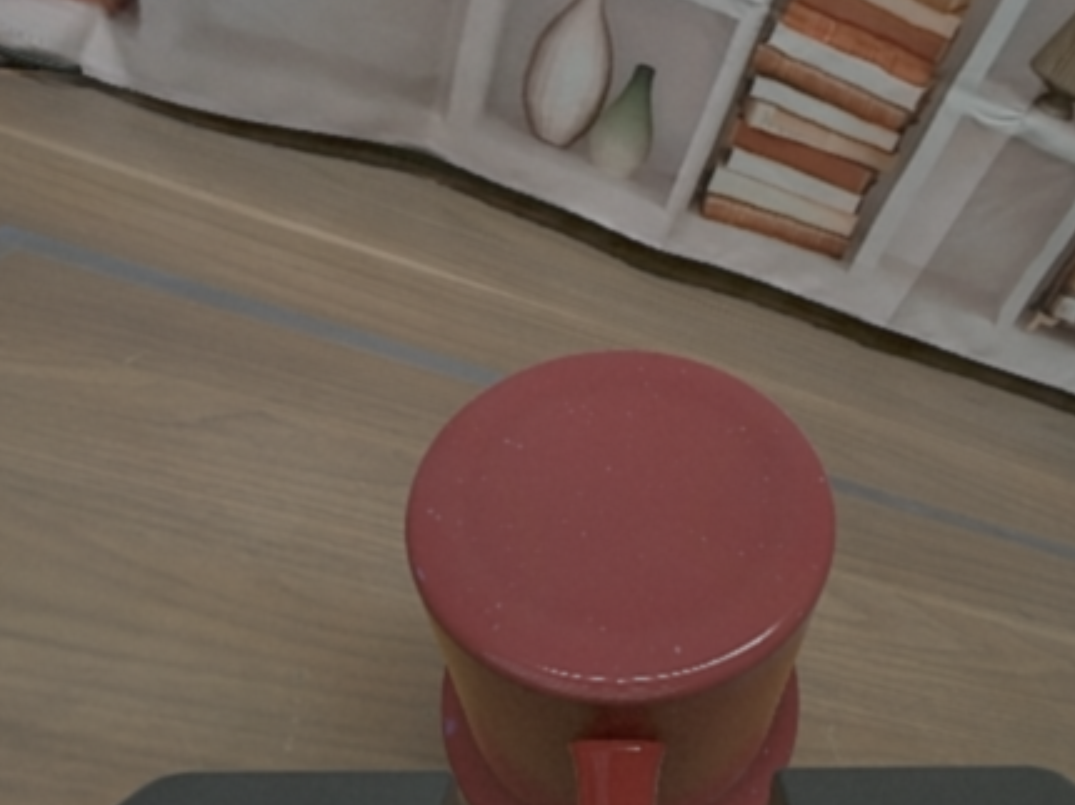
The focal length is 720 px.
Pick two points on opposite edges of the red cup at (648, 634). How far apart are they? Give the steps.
Physical size ~ 6.9 cm
Opposite edges: (445, 675), (817, 601)
Apparent size = sqrt((817 - 445)**2 + (675 - 601)**2) = 379 px
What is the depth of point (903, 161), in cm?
56.9
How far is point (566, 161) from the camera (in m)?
0.57
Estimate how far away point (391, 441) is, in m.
0.35
